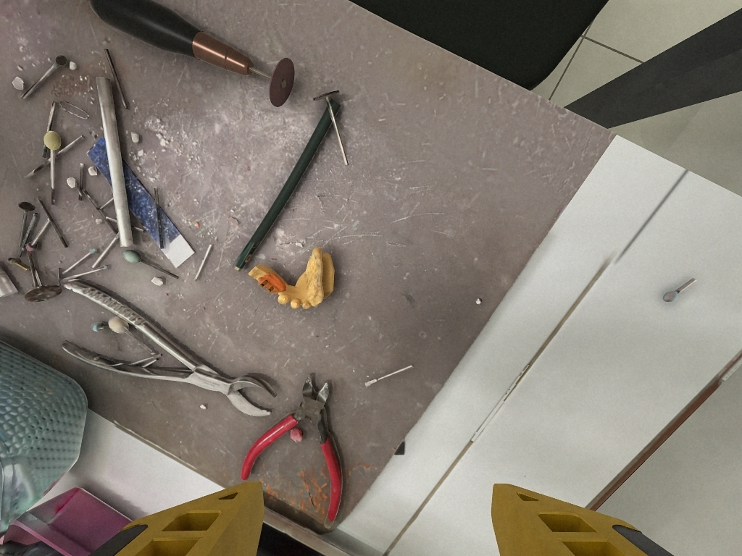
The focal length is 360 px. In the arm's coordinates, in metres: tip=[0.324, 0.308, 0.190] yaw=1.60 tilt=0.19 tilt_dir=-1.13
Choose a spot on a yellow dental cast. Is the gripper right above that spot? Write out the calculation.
Yellow dental cast: at (306, 296)
Where the gripper would land: (410, 325)
Offset right in the picture ≈ -0.071 m
Offset up in the picture ≈ 0.023 m
Picture right, in the arm's axes = (cos(yaw), sin(yaw)) = (cos(1.60), sin(1.60)) = (-0.029, 1.000)
Picture up, in the arm's axes = (-sin(yaw), cos(yaw)) = (-1.000, -0.029)
Move = offset right * picture right + offset up * picture up = -0.071 * (-0.029, 1.000) + 0.023 * (-1.000, -0.029) = (-0.021, -0.072) m
Target = tip + move = (0.324, 0.308) + (-0.021, -0.072) = (0.303, 0.236) m
Length of the move = sqrt((-0.021)^2 + (-0.072)^2) = 0.075 m
Lined up (within 0.02 m)? 0.075 >= 0.02, so no
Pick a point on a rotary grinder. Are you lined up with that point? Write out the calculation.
Rotary grinder: at (134, 21)
Where the gripper would land: (410, 325)
Offset right in the picture ≈ -0.165 m
Offset up in the picture ≈ 0.189 m
Picture right, in the arm's axes = (cos(yaw), sin(yaw)) = (cos(1.60), sin(1.60)) = (-0.029, 1.000)
Picture up, in the arm's axes = (-sin(yaw), cos(yaw)) = (-1.000, -0.029)
Move = offset right * picture right + offset up * picture up = -0.165 * (-0.029, 1.000) + 0.189 * (-1.000, -0.029) = (-0.184, -0.170) m
Target = tip + move = (0.324, 0.308) + (-0.184, -0.170) = (0.140, 0.138) m
Length of the move = sqrt((-0.184)^2 + (-0.170)^2) = 0.251 m
Lined up (within 0.02 m)? 0.251 >= 0.02, so no
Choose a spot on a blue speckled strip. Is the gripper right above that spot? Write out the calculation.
Blue speckled strip: at (146, 216)
Where the gripper would land: (410, 325)
Offset right in the picture ≈ -0.199 m
Offset up in the picture ≈ 0.074 m
Picture right, in the arm's axes = (cos(yaw), sin(yaw)) = (cos(1.60), sin(1.60)) = (-0.029, 1.000)
Picture up, in the arm's axes = (-sin(yaw), cos(yaw)) = (-1.000, -0.029)
Move = offset right * picture right + offset up * picture up = -0.199 * (-0.029, 1.000) + 0.074 * (-1.000, -0.029) = (-0.068, -0.201) m
Target = tip + move = (0.324, 0.308) + (-0.068, -0.201) = (0.256, 0.107) m
Length of the move = sqrt((-0.068)^2 + (-0.201)^2) = 0.212 m
Lined up (within 0.02 m)? 0.212 >= 0.02, so no
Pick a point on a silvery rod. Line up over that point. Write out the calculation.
Silvery rod: at (113, 153)
Where the gripper would land: (410, 325)
Offset right in the picture ≈ -0.211 m
Offset up in the picture ≈ 0.118 m
Picture right, in the arm's axes = (cos(yaw), sin(yaw)) = (cos(1.60), sin(1.60)) = (-0.029, 1.000)
Picture up, in the arm's axes = (-sin(yaw), cos(yaw)) = (-1.000, -0.029)
Move = offset right * picture right + offset up * picture up = -0.211 * (-0.029, 1.000) + 0.118 * (-1.000, -0.029) = (-0.112, -0.214) m
Target = tip + move = (0.324, 0.308) + (-0.112, -0.214) = (0.212, 0.094) m
Length of the move = sqrt((-0.112)^2 + (-0.214)^2) = 0.242 m
Lined up already (within 0.02 m)? 0.242 >= 0.02, so no
